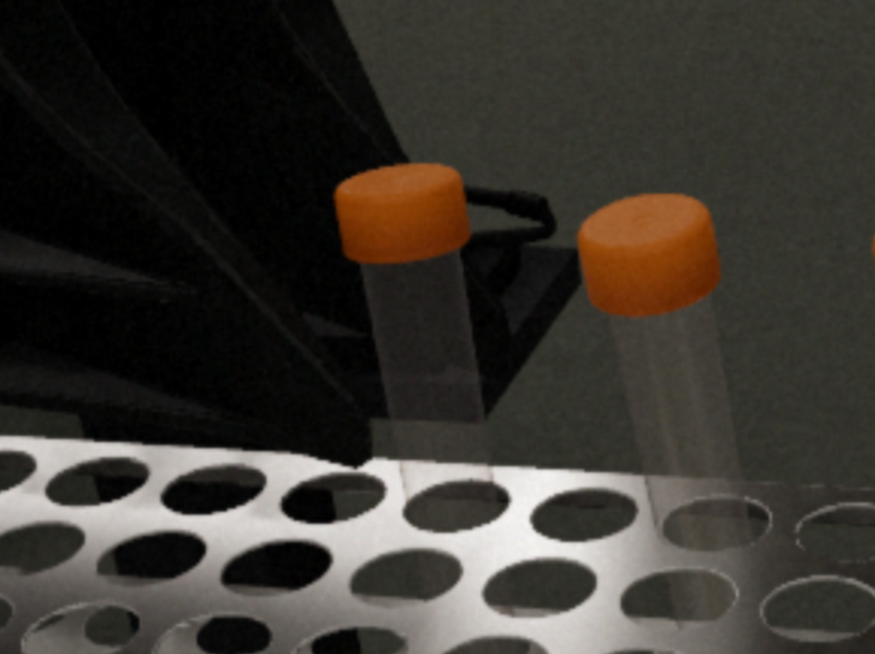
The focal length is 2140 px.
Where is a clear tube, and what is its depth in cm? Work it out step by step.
Position in the image: (413, 355)
Endpoints: (387, 402), (480, 386)
Span in the image = √((480 − 387)² + (402 − 386)²) = 94 px
Physical span ≈ 1.6 cm
Distance from the camera = focal length × physical span / span in the image = 2140 × 1.6 / 94 = 36.4 cm
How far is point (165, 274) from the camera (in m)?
0.349
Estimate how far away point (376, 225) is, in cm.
34.1
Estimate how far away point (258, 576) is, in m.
0.662
